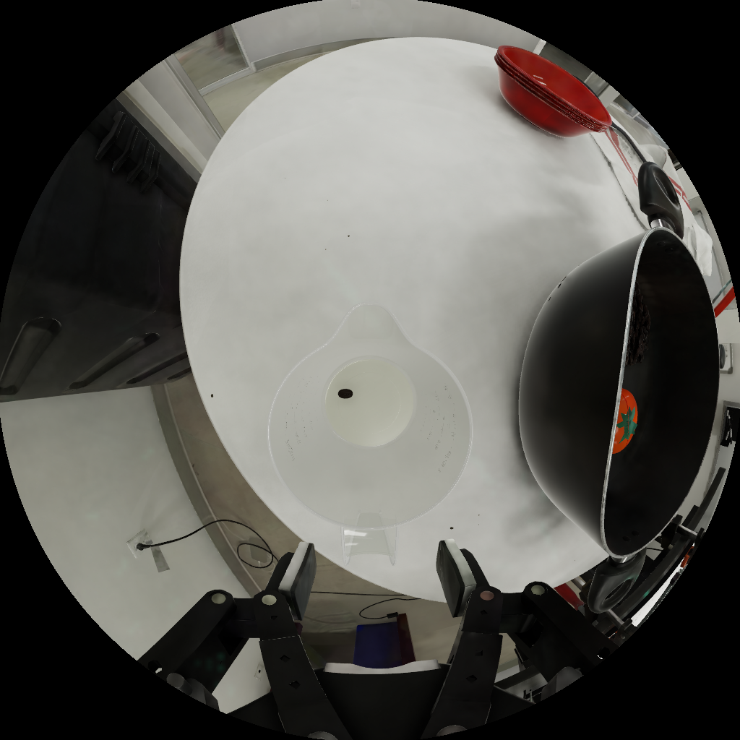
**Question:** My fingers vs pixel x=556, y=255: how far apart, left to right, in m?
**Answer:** Just about 0.167 metres right.

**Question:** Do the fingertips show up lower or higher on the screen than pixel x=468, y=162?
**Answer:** In the photo, the fingertips appear lower than pixel x=468, y=162.

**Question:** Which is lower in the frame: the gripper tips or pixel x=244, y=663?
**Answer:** In the frame, pixel x=244, y=663 appears lower than the gripper tips.

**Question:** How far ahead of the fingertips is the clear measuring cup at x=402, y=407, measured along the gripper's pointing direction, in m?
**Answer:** 0.068 metres forward.

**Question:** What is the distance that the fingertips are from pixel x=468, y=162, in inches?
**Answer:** 11.9 inches.

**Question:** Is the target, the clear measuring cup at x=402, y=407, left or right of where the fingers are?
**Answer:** Right, no doubt.

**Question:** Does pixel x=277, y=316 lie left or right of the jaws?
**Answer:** Easy: left.

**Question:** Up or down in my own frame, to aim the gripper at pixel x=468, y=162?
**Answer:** In the gripper's own frame, the vertical direction toward pixel x=468, y=162 is up.

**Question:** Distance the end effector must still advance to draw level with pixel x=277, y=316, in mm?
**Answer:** Approx. 65 millimetres.

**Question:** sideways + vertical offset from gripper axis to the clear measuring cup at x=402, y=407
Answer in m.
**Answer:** It's 0.020 metres right and 0.067 metres up in the gripper's frame.

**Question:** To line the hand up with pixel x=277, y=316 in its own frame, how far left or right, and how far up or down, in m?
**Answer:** The sideways and vertical offset from the gripper's axis to pixel x=277, y=316 is 0.071 metres left and 0.132 metres up.

